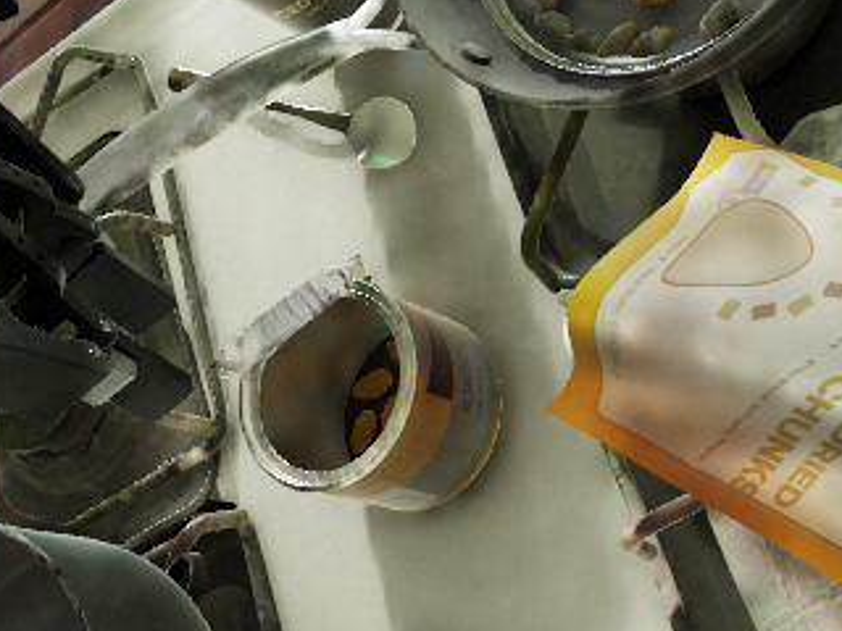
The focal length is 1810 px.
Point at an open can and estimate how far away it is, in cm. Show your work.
Position in the image: (440, 393)
Edges: (250, 323), (476, 475)
Size in the image = sqrt((476 - 250)**2 + (475 - 323)**2) = 272 px
Physical size ~ 10.8 cm
Depth = focal length * physical size / size in the image = 1810 * 10.8 / 272 = 71.9 cm
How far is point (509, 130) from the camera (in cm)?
76.0
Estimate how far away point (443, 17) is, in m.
0.706
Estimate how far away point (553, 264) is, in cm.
72.1
